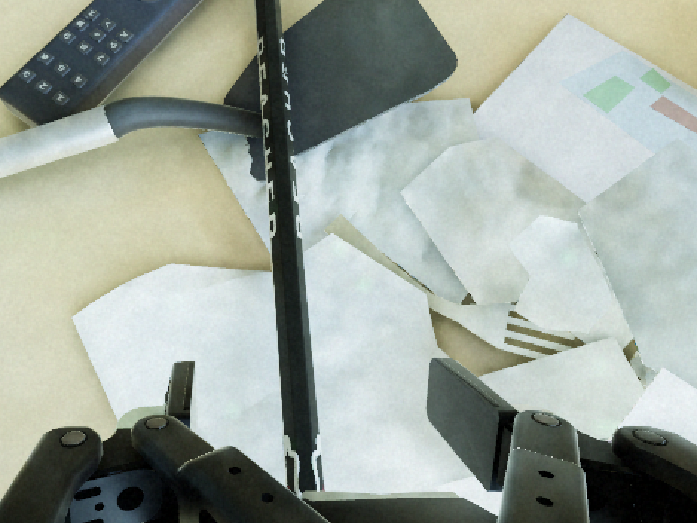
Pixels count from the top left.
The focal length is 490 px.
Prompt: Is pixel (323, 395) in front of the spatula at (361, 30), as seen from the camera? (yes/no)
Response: Yes

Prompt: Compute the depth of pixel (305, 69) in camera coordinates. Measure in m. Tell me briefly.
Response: From the lens, pixel (305, 69) is about 0.292 meters away.

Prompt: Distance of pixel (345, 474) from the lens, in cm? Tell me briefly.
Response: Looking through the camera, pixel (345, 474) is about 24.0 centimeters away.

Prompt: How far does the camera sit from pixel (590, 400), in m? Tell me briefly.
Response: In this image, the depth of pixel (590, 400) is roughly 0.263 meters.

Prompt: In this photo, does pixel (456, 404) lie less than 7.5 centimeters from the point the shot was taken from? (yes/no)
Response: No

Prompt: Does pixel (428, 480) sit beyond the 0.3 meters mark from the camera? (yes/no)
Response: No

